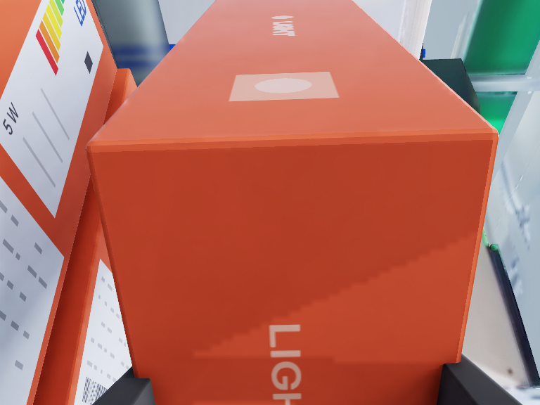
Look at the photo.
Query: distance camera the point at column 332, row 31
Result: Its depth is about 14 centimeters.
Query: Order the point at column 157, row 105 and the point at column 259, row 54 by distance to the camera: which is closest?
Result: Looks like the point at column 157, row 105.
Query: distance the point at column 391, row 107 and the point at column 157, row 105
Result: ~4 centimeters
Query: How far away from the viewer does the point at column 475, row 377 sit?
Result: 8 centimeters from the camera.
